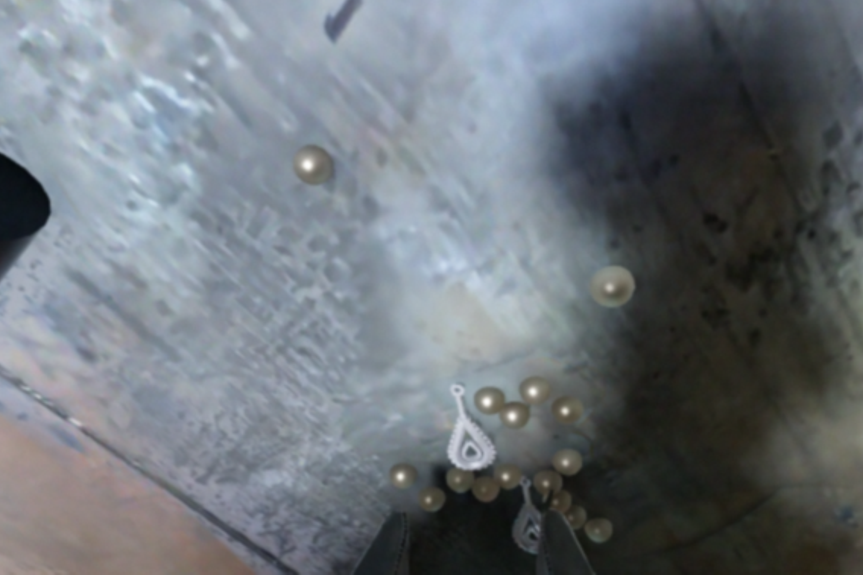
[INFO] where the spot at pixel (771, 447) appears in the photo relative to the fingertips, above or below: Above
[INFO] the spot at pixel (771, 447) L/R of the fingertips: Right
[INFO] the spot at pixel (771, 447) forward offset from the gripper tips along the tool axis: 2 cm
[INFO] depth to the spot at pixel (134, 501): 12 cm
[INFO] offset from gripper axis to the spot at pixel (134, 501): Left 9 cm and down 2 cm
